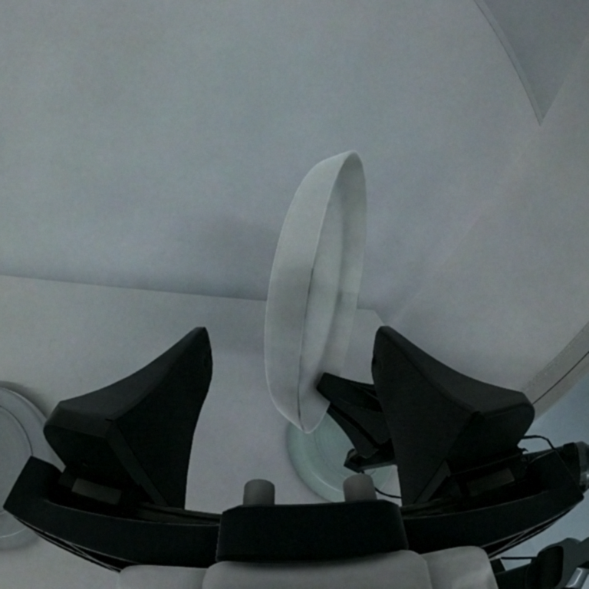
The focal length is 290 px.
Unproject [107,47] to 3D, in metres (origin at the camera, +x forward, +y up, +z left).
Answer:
(0.188, 0.266, 0.201)

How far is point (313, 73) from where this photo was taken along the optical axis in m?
0.30

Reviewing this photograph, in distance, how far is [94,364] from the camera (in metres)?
0.31

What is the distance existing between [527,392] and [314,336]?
0.82 meters

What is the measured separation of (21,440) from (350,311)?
366 mm

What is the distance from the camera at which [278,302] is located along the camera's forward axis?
0.12 m

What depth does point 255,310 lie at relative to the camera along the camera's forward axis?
1.787ft

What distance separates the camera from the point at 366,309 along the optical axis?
76.0cm

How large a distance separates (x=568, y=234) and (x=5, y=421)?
1014mm

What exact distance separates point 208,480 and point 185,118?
0.42 m

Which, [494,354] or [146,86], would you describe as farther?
[494,354]

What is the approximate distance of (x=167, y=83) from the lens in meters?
0.25

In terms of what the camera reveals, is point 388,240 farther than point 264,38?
Yes

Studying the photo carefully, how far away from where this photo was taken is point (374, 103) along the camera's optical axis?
1.179 feet

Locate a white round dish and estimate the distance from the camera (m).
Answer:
[317,304], 0.200 m

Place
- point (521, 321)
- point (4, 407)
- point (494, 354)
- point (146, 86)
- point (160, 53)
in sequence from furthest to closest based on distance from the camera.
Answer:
point (494, 354), point (521, 321), point (146, 86), point (160, 53), point (4, 407)

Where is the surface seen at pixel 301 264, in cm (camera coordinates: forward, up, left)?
(10.9, 1.1, -0.3)

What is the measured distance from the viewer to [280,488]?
307 millimetres
